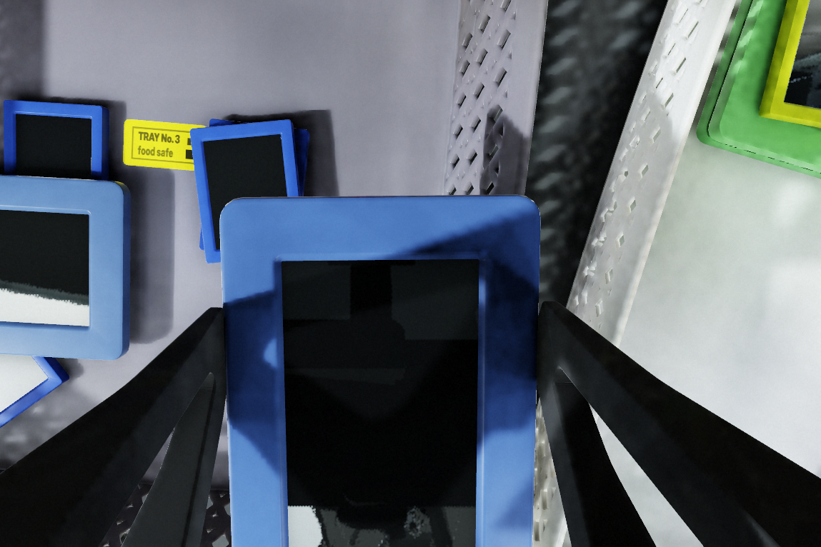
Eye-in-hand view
Question: Which one's closer to the fingers, the green mirror seen at <797, 142> or the blue mirror seen at <302, 152>? Reply in plain English.
Answer: Looks like the blue mirror.

